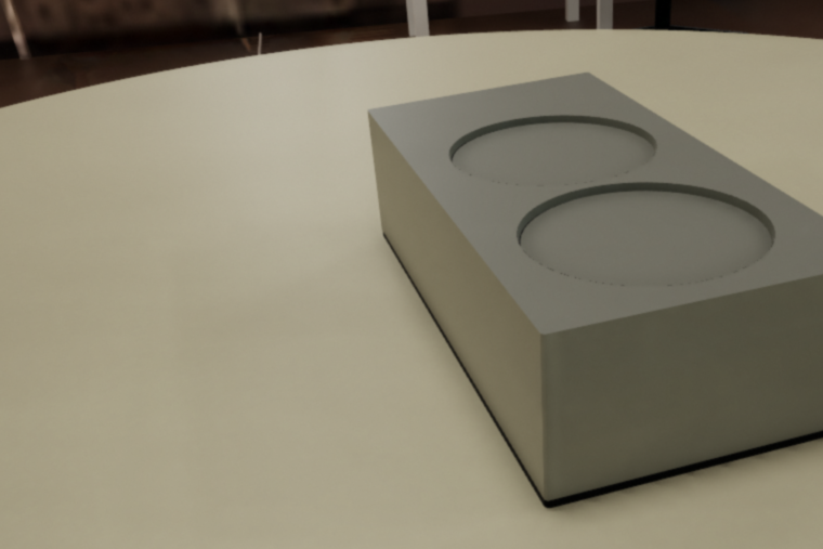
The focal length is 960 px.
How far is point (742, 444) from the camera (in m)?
0.331
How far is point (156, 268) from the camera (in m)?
0.500
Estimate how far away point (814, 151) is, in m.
0.578
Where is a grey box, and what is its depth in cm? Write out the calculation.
Position in the image: (514, 198)
Edges: (431, 316), (821, 215)
Size in pixels = sqrt((821 - 431)**2 + (316 - 215)**2) = 403 px
Real size ~ 15.9 cm
Depth = focal length * real size / size in pixels = 960 * 15.9 / 403 = 37.9 cm
